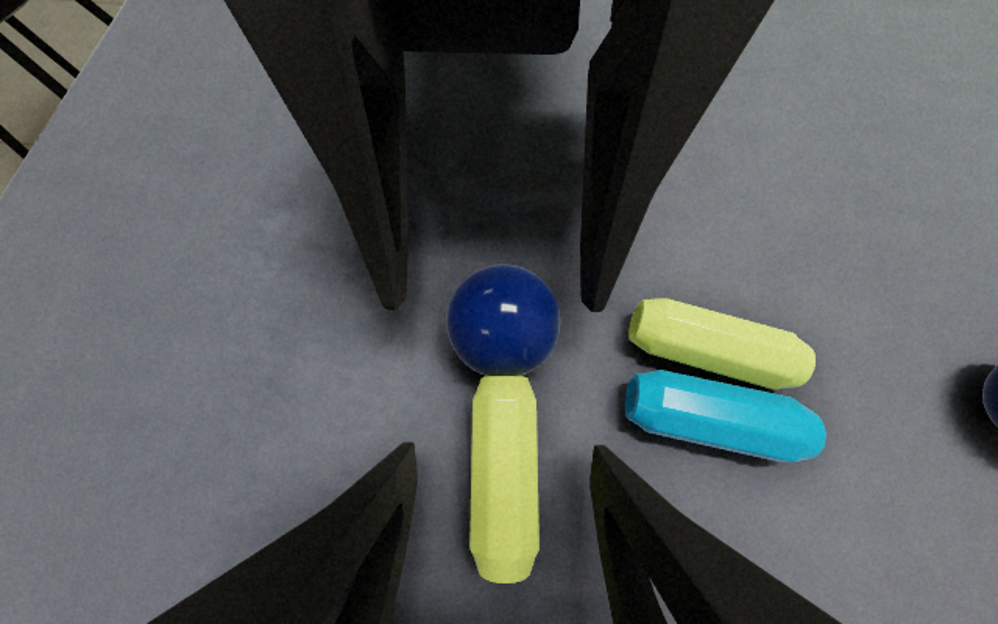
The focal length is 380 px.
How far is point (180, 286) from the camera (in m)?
0.142
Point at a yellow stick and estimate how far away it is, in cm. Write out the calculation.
Pixel: (498, 425)
Endpoints: (470, 479), (537, 479)
Size in the image = 537 − 470 = 67 px
Real size ≈ 1.8 cm
Distance = focal length × real size ÷ size in the image = 380 × 1.8 ÷ 67 = 10.2 cm
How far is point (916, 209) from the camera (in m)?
0.148
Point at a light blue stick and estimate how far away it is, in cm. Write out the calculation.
Pixel: (763, 415)
Endpoints: (718, 449), (732, 385)
Size in the image = √((732 − 718)² + (449 − 385)²) = 66 px
Real size ≈ 1.9 cm
Distance = focal length × real size ÷ size in the image = 380 × 1.9 ÷ 66 = 10.9 cm
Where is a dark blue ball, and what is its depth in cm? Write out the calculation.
Pixel: (502, 300)
Endpoints: (445, 319), (559, 319)
Size in the image = 559 − 445 = 114 px
Real size ≈ 3.2 cm
Distance = focal length × real size ÷ size in the image = 380 × 3.2 ÷ 114 = 10.7 cm
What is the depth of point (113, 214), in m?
0.152
